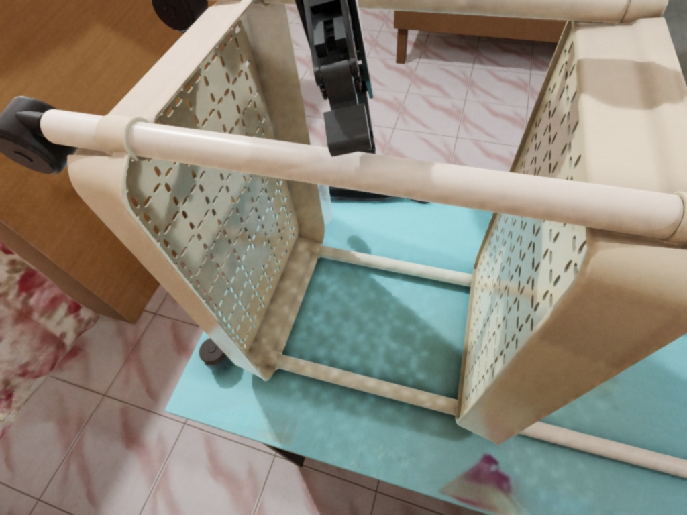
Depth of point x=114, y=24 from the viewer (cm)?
approximately 110.3 centimetres

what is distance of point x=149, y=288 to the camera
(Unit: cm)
approximately 144.9 centimetres

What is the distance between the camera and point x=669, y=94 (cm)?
approximately 20.8 centimetres

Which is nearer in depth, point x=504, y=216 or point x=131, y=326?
point x=504, y=216

